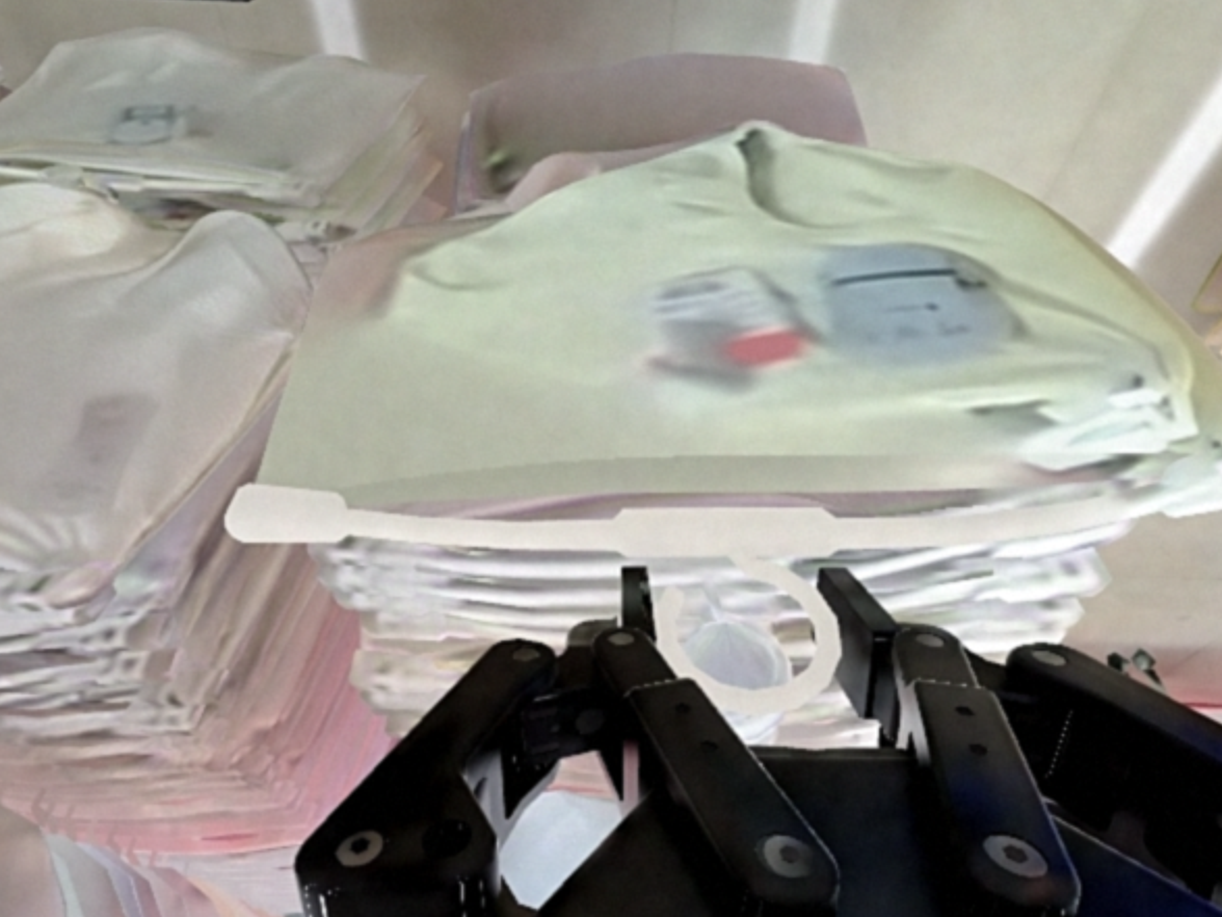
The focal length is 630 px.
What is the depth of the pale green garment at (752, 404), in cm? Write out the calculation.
Real size ≈ 30.5 cm
Edges: (330, 257), (1098, 525)
Size in pixels = √((1098 − 330)² + (525 − 257)²) = 813 px
Depth = focal length × real size / size in pixels = 630 × 30.5 / 813 = 23.6 cm
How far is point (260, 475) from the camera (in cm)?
20.2
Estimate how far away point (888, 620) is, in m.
0.133
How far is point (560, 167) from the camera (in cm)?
36.3
